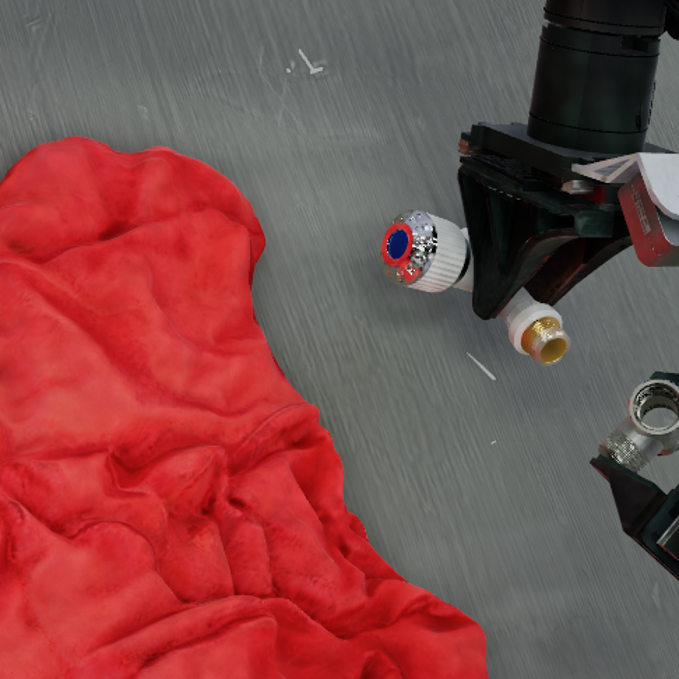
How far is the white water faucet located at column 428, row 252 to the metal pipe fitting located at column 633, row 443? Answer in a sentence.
It comes to 0.185 metres.
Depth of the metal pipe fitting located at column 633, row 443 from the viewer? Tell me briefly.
Maybe 1.045 metres.
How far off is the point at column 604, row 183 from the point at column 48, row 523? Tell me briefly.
About 0.299 metres apart.
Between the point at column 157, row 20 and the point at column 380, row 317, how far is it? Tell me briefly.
Somewhere around 0.197 metres.
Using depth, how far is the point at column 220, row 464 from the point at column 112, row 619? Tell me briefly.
~0.091 metres
